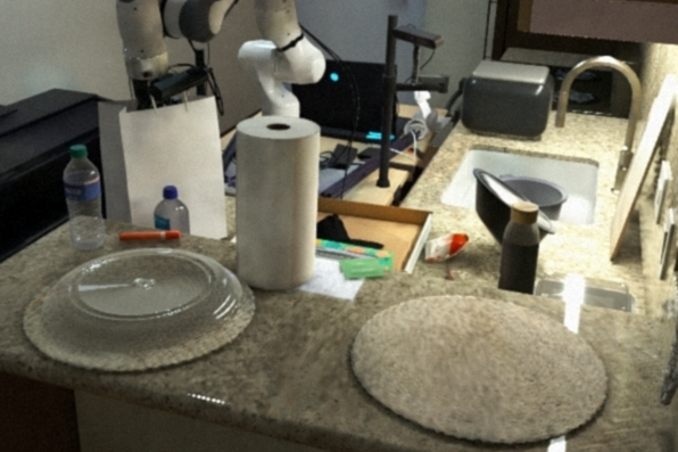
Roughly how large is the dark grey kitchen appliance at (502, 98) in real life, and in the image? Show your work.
Real size ≈ 29.3 cm
Edges: (461, 94), (551, 104)
Size in the image = sqrt((551 - 461)^2 + (104 - 94)^2) = 91 px
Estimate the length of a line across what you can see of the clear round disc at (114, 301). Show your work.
Real size ≈ 32.8 cm
Edges: (41, 310), (241, 288)
Size in the image = sqrt((241 - 41)^2 + (310 - 288)^2) = 201 px
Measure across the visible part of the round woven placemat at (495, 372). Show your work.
Real size ≈ 38.6 cm
Edges: (350, 354), (608, 386)
Size in the image = sqrt((608 - 350)^2 + (386 - 354)^2) = 260 px
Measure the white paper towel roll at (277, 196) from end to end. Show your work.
Real size ≈ 30.8 cm
Edges: (277, 116), (277, 290)
Size in the image = 290 - 116 = 174 px
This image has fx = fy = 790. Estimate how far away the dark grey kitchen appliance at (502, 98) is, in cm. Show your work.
Depth = focal length * real size / size in the image = 790 * 29.3 / 91 = 254.4 cm
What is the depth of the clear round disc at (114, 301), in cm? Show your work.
Depth = focal length * real size / size in the image = 790 * 32.8 / 201 = 128.9 cm
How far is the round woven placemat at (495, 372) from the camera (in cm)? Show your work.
Depth = focal length * real size / size in the image = 790 * 38.6 / 260 = 117.3 cm
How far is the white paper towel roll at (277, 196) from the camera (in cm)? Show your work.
Depth = focal length * real size / size in the image = 790 * 30.8 / 174 = 139.8 cm
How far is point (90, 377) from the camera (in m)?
1.163
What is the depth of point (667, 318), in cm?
130.1
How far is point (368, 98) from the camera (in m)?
2.768
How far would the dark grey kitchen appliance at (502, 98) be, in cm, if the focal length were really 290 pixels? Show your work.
Depth = focal length * real size / size in the image = 290 * 29.3 / 91 = 93.4 cm
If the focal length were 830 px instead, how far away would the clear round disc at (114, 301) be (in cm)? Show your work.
Depth = focal length * real size / size in the image = 830 * 32.8 / 201 = 135.4 cm
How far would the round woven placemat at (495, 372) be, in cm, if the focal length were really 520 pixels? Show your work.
Depth = focal length * real size / size in the image = 520 * 38.6 / 260 = 77.2 cm
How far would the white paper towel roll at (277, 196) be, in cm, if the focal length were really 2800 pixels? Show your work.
Depth = focal length * real size / size in the image = 2800 * 30.8 / 174 = 495.6 cm
